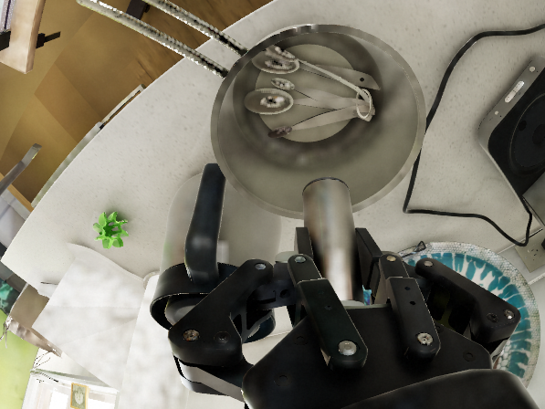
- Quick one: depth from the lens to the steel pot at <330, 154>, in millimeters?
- Approximately 321 millimeters.
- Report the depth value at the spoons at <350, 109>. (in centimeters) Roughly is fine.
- Approximately 29 centimeters.
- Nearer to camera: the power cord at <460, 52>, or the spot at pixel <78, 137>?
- The power cord at <460, 52>.
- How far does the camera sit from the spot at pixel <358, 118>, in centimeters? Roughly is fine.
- Approximately 30 centimeters.
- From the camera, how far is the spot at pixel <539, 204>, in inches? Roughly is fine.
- Approximately 12 inches.
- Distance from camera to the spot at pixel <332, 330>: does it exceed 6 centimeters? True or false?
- True.
